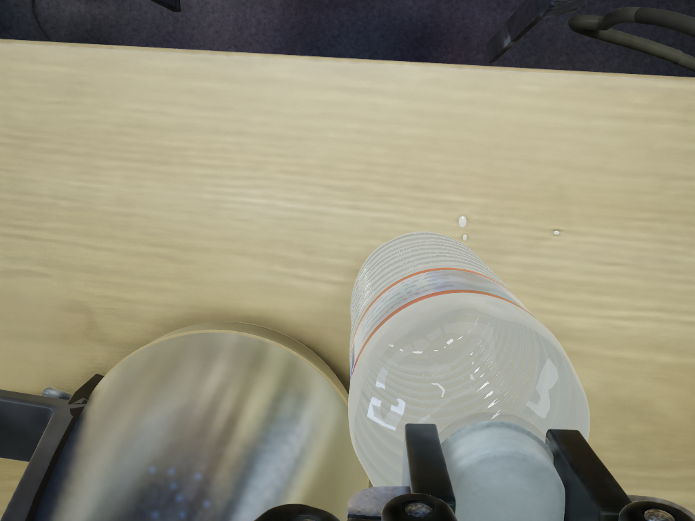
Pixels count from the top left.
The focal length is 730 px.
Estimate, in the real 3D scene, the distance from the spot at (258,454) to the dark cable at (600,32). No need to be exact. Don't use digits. fourteen inches
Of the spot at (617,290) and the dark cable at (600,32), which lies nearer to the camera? the spot at (617,290)
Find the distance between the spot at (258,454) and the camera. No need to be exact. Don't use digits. ten inches
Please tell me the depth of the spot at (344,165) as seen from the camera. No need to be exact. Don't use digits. fourteen inches
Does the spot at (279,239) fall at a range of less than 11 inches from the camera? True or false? false
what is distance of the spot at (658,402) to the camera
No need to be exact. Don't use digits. fifteen inches
